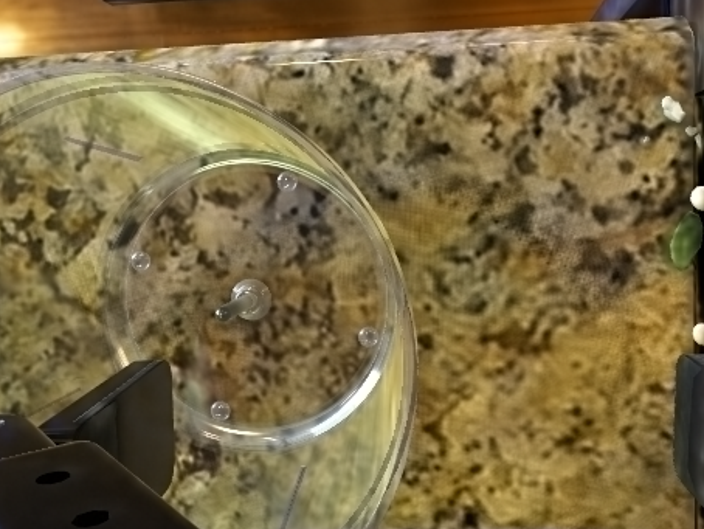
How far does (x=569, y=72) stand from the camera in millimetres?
238

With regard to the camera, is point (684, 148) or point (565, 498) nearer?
point (684, 148)

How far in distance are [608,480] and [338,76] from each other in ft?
0.561

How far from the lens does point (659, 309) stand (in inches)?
9.53

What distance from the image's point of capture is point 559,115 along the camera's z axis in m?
0.241

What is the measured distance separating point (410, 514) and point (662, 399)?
0.325 ft

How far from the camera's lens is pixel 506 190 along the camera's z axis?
0.809ft

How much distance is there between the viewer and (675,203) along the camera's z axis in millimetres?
237

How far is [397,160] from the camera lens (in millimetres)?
252

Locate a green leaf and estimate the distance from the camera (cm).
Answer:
[679, 244], 23.6 cm

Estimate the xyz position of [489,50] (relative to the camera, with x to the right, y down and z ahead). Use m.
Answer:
(0.047, -0.073, 0.242)

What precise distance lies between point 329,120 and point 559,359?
0.116 m

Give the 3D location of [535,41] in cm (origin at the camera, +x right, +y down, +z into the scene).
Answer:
(6.3, -7.6, 24.0)

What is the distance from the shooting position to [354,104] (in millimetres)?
252

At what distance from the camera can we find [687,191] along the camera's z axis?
23.6 centimetres

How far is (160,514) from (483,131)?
0.213 m
